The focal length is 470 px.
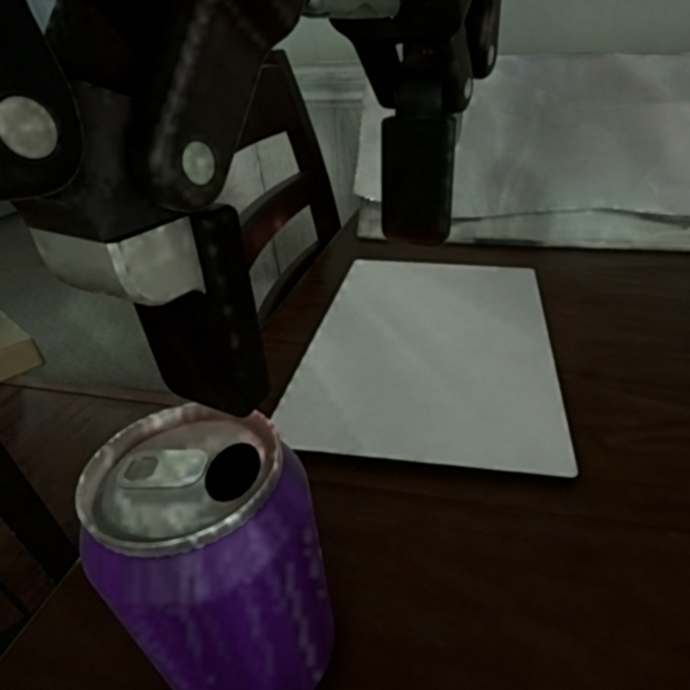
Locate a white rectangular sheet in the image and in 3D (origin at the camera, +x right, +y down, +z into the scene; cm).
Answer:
(441,398), at (7.1, 4.0, 32.6)

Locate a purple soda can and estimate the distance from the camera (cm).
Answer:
(219, 488), 13.1 cm

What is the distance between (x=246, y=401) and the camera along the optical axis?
84 millimetres

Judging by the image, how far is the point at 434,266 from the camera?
1.694ft

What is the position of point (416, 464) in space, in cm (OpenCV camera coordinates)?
(4.6, 7.6, 28.0)

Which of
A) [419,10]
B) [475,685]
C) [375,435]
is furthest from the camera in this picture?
[375,435]

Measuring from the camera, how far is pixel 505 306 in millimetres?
431

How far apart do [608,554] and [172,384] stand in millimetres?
236

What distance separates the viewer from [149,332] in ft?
0.290

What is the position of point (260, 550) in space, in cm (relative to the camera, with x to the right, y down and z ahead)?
(-2.2, 5.6, 12.4)

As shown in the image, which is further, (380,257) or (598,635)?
(380,257)

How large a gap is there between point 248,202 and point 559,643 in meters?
1.008

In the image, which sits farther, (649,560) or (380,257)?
(380,257)

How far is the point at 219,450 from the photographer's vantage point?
0.144m

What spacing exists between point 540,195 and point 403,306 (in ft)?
0.877

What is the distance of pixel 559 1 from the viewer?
28.81 inches

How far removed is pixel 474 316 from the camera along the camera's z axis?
420mm

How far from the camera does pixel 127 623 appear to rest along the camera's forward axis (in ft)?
0.428

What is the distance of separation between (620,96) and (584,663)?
63.6cm
